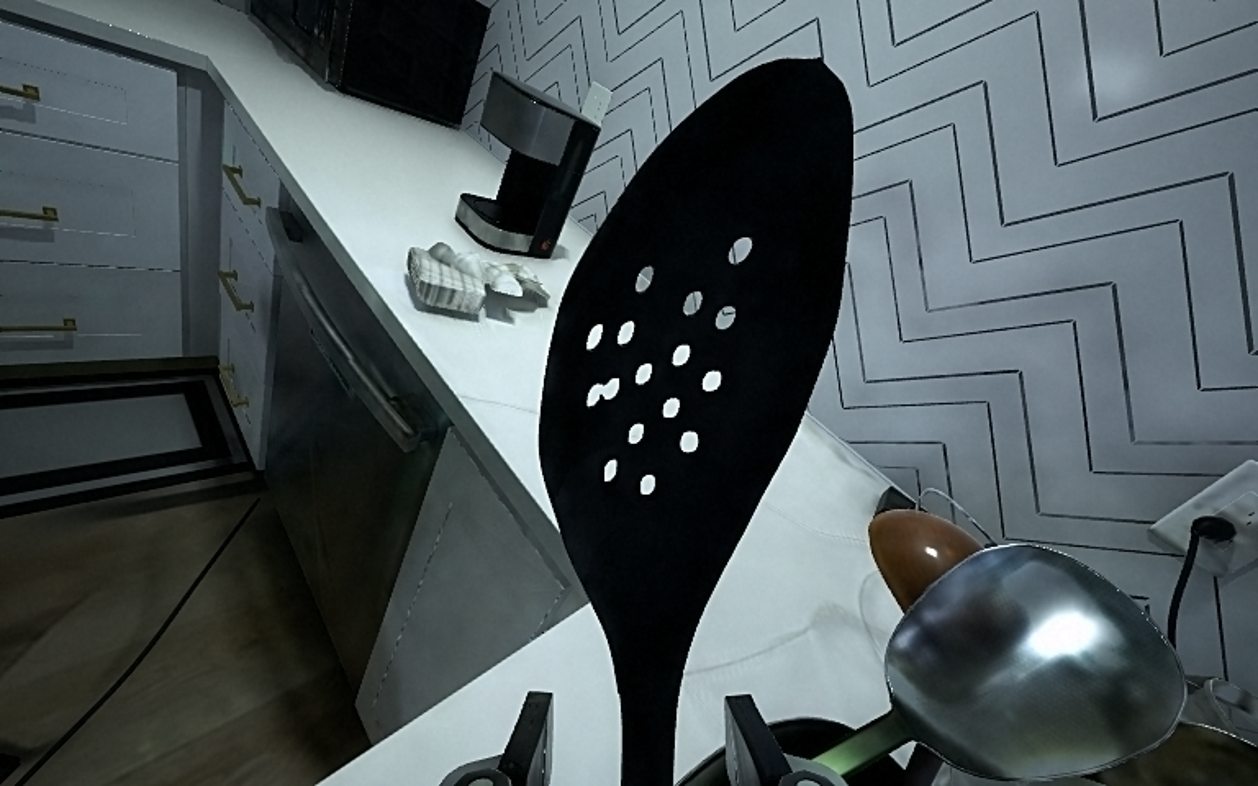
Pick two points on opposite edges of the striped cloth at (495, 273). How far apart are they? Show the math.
Real size ≈ 16.4 cm
Edges: (434, 256), (545, 288)
Size in pixels = √((545 − 434)² + (288 − 256)²) = 116 px
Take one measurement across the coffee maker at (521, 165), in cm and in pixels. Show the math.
Real size ≈ 26.4 cm
Edges: (489, 248), (549, 95)
Size in pixels = √((549 − 489)² + (248 − 95)²) = 164 px
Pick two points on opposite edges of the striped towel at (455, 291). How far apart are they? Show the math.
Real size ≈ 10.6 cm
Edges: (408, 268), (482, 304)
Size in pixels = √((482 − 408)² + (304 − 268)²) = 82 px
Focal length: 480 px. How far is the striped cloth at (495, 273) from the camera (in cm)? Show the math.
Depth = focal length × real size / size in pixels = 480 × 16.4 / 116 = 67.9 cm
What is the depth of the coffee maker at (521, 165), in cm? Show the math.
Depth = focal length × real size / size in pixels = 480 × 26.4 / 164 = 77.3 cm
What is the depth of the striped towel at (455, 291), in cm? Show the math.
Depth = focal length × real size / size in pixels = 480 × 10.6 / 82 = 62.0 cm
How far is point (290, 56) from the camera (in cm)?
126.1
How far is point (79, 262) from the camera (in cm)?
106.9
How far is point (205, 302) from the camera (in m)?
1.294
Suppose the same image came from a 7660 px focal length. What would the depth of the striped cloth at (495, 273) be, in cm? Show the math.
Depth = focal length × real size / size in pixels = 7660 × 16.4 / 116 = 1083.0 cm
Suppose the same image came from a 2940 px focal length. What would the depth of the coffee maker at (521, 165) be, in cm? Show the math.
Depth = focal length × real size / size in pixels = 2940 × 26.4 / 164 = 473.3 cm
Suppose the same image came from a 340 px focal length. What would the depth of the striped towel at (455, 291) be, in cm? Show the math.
Depth = focal length × real size / size in pixels = 340 × 10.6 / 82 = 44.0 cm
